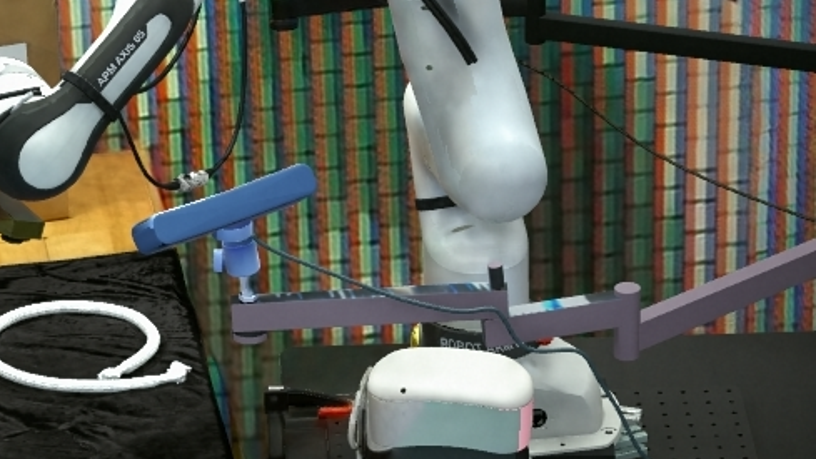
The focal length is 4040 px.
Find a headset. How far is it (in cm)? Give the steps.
Pixel: (479, 404)
Edge pixels: (362, 447), (528, 451)
Span in the image = sqrt((528 - 362)^2 + (451 - 447)^2) = 166 px
True span: about 16.9 cm
Distance = focal length * true span / span in the image = 4040 * 16.9 / 166 = 411.3 cm
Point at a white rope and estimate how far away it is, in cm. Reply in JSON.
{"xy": [177, 376], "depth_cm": 439.4}
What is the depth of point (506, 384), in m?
4.043
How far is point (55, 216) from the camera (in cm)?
476.5
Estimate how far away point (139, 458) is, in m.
4.260
